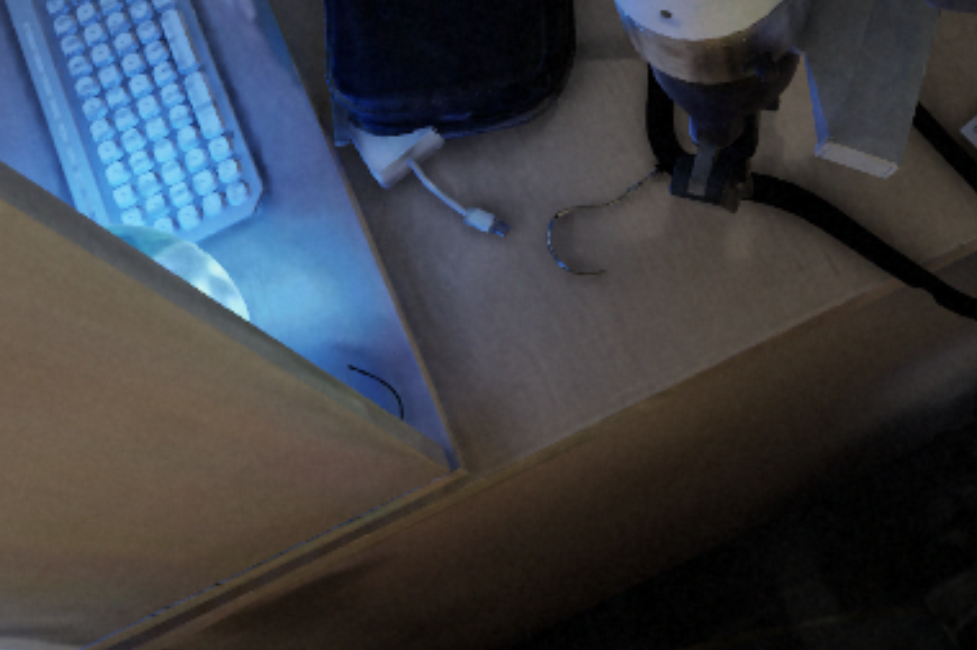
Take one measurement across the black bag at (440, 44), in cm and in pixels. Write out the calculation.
Real size: about 15.5 cm
Endpoints: (326, 50), (575, 38)
Apparent size = sqrt((575 - 326)^2 + (50 - 38)^2) = 249 px
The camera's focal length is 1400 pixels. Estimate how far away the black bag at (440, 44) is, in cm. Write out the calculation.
Depth = focal length * real size / apparent size = 1400 * 15.5 / 249 = 87.1 cm
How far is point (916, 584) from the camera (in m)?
1.468
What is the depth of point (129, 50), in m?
0.926
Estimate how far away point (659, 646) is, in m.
1.527
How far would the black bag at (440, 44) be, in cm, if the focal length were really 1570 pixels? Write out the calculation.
Depth = focal length * real size / apparent size = 1570 * 15.5 / 249 = 97.7 cm
